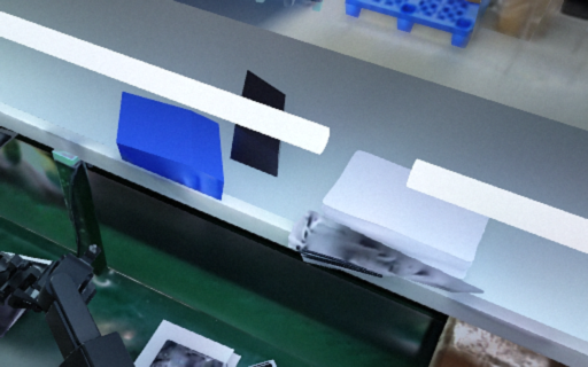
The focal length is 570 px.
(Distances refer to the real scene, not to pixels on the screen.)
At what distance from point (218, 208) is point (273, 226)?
0.126 m

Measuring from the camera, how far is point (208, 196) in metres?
1.154

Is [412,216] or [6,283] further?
[6,283]

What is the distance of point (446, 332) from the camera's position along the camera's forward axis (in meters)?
1.489

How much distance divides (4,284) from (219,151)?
0.597 m

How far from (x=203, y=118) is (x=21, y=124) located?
0.425m

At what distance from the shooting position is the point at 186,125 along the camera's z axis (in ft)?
4.002

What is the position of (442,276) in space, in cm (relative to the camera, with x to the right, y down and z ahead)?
(26.4, 16.6, 101.2)

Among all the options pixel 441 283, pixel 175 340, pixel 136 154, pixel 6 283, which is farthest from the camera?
pixel 175 340

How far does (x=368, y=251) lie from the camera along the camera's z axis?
105.1 cm

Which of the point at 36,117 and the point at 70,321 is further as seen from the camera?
the point at 36,117

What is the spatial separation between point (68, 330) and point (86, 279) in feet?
0.413

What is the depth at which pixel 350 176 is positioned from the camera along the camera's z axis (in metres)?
1.160

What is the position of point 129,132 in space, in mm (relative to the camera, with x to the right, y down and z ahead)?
(-350, -108, 1208)

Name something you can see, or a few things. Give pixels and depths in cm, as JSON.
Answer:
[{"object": "overhead rack beam", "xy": [83, 149], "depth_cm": 124.4}, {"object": "blue bin", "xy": [156, 146], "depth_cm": 117.2}]

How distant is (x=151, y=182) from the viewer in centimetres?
120.7

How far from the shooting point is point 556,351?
97.7 cm

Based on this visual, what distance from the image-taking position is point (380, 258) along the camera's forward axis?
41.07 inches
